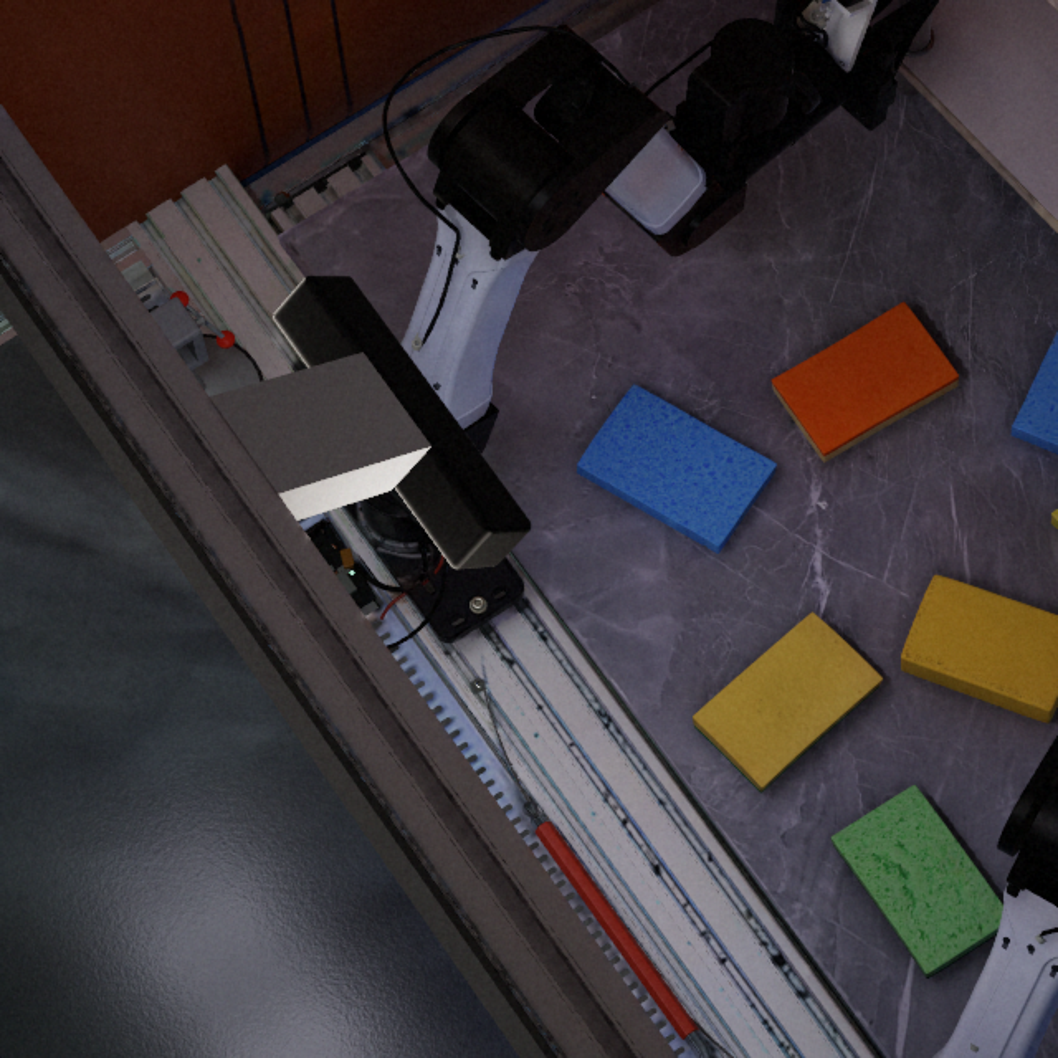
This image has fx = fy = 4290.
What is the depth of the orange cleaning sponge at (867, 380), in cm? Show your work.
Real size ≈ 11.5 cm
Edge pixels: (796, 423), (933, 342)
Size in the image = √((933 − 796)² + (423 − 342)²) = 159 px
Distance from the camera = focal length × real size / size in the image = 4290 × 11.5 / 159 = 310.3 cm
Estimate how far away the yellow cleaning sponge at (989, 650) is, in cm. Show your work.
Real size ≈ 7.3 cm
Edge pixels: (972, 697), (1009, 598)
Size in the image = √((1009 − 972)² + (697 − 598)²) = 106 px
Distance from the camera = focal length × real size / size in the image = 4290 × 7.3 / 106 = 295.4 cm
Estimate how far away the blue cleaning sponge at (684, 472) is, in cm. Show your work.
Real size ≈ 12.2 cm
Edge pixels: (602, 425), (748, 509)
Size in the image = √((748 − 602)² + (509 − 425)²) = 168 px
Distance from the camera = focal length × real size / size in the image = 4290 × 12.2 / 168 = 311.5 cm
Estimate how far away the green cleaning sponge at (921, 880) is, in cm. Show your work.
Real size ≈ 11.8 cm
Edge pixels: (872, 810), (971, 951)
Size in the image = √((971 − 872)² + (951 − 810)²) = 172 px
Distance from the camera = focal length × real size / size in the image = 4290 × 11.8 / 172 = 294.3 cm
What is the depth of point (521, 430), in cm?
305.2
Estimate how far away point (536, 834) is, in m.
2.920
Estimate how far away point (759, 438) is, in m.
3.040
